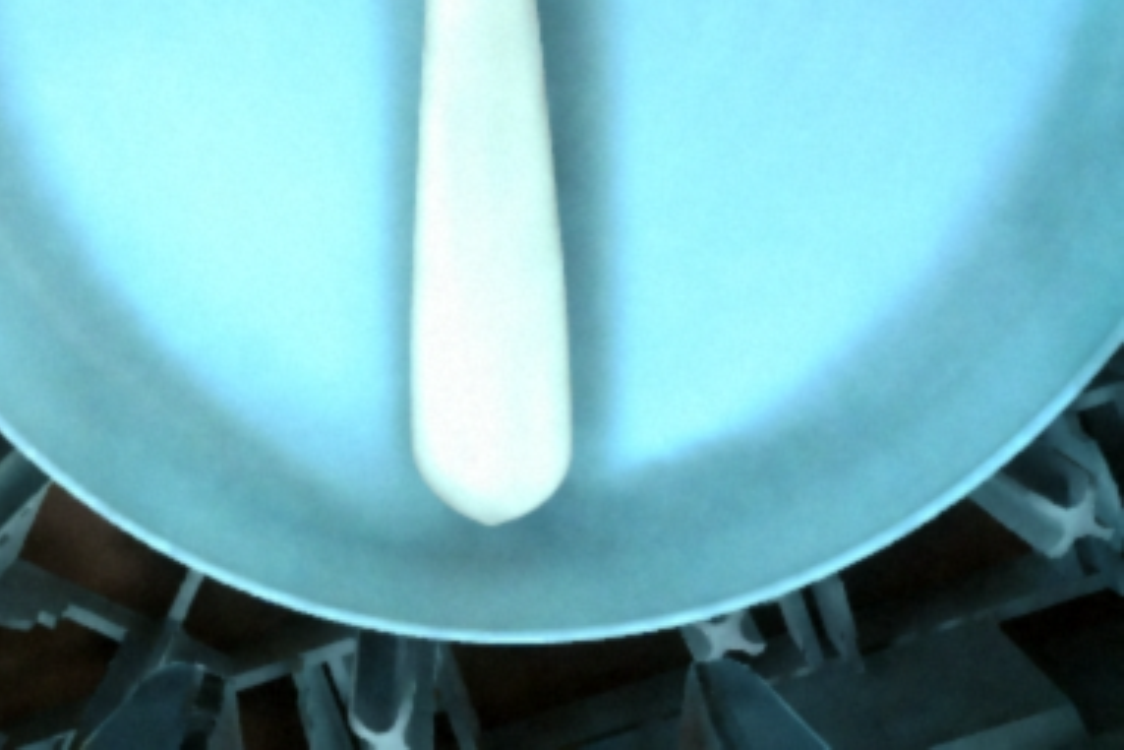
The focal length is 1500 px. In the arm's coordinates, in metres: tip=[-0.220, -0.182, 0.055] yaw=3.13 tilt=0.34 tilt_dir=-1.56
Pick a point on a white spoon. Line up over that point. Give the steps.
White spoon: pixel (488, 69)
Where the gripper would land: (441, 386)
Offset right in the picture ≈ 0.008 m
Offset up in the picture ≈ 0.043 m
Picture right, in the arm's axes = (cos(yaw), sin(yaw)) = (cos(3.13), sin(3.13)) = (-1.000, 0.012)
Picture up, in the arm's axes = (-sin(yaw), cos(yaw)) = (-0.012, -1.000)
Move = offset right × picture right + offset up × picture up = 0.008 × (-1.000, 0.012) + 0.043 × (-0.012, -1.000) = (-0.009, -0.043) m
Goal = tip + move = (-0.220, -0.182) + (-0.009, -0.043) = (-0.229, -0.225) m
Distance to move = √((-0.009)² + (-0.043)²) = 0.044 m
Lined up before moving (within 0.02 m)? 0.044 ≥ 0.02, so no
